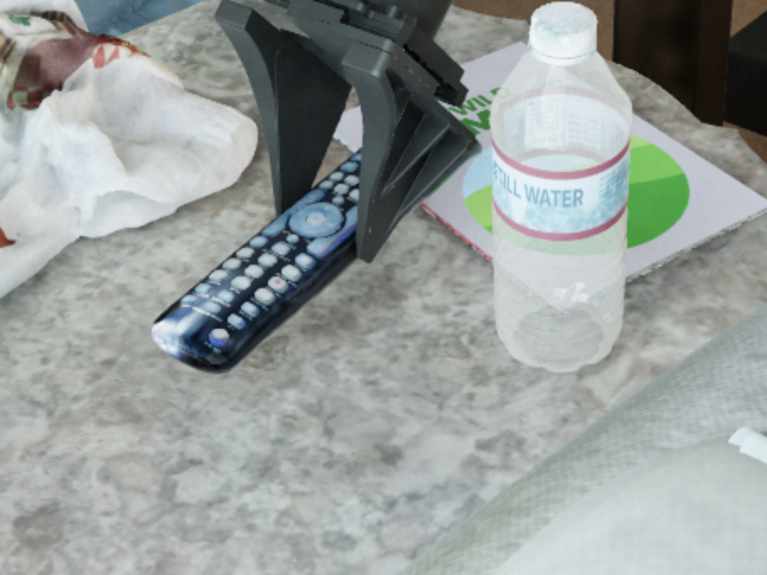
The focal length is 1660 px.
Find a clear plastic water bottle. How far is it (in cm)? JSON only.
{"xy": [553, 243], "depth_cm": 75.6}
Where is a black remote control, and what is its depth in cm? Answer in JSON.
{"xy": [199, 326], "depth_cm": 75.1}
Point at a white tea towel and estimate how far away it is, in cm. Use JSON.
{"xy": [48, 107], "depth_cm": 92.8}
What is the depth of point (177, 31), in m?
1.10
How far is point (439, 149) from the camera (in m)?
0.81
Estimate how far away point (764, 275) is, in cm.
87.7
